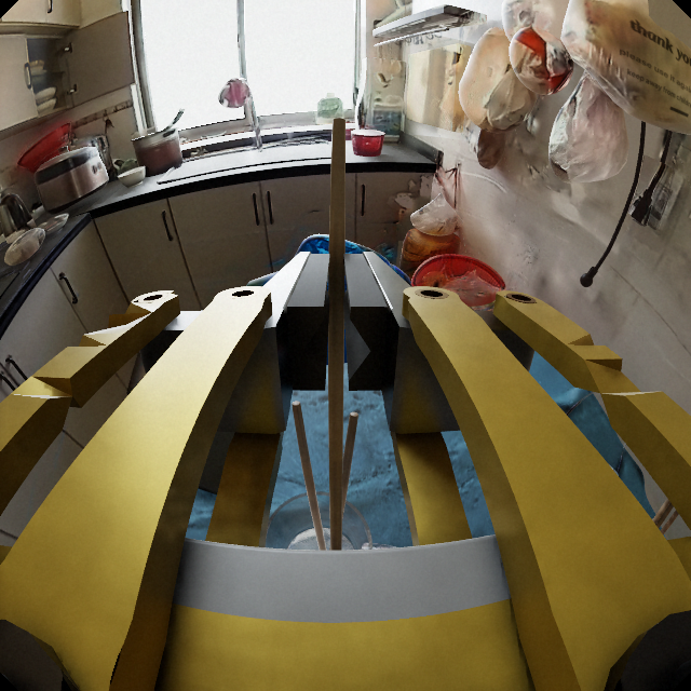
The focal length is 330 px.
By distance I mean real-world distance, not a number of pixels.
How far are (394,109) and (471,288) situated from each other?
1.011 m

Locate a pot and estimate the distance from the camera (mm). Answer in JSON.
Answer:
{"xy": [161, 143], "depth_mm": 1124}

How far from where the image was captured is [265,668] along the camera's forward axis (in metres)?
0.011

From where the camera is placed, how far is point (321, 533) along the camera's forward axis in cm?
24.7

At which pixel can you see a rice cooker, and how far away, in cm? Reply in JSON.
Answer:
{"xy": [79, 171], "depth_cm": 85.2}

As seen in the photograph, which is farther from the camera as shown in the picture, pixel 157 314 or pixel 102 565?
pixel 157 314

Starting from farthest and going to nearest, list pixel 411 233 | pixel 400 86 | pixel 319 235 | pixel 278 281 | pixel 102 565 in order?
pixel 400 86 > pixel 411 233 > pixel 319 235 > pixel 278 281 > pixel 102 565

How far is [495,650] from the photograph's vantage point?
0.011m

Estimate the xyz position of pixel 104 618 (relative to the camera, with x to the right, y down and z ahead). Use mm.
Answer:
(-11, 13, 8)

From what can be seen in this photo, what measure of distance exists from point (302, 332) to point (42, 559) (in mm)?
60

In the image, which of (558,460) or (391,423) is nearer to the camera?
(558,460)

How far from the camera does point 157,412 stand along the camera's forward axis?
2.4 cm

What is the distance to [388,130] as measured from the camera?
4.382 ft

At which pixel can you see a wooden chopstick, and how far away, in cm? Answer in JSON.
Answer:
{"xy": [339, 341], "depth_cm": 13.3}

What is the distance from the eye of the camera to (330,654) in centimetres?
1.2

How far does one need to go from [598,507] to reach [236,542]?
0.044 meters

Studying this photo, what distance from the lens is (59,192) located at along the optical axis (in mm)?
843

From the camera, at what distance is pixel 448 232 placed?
1022 millimetres

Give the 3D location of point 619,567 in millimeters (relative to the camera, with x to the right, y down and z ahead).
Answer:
(15, 12, 10)

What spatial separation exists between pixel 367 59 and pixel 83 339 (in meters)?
1.645
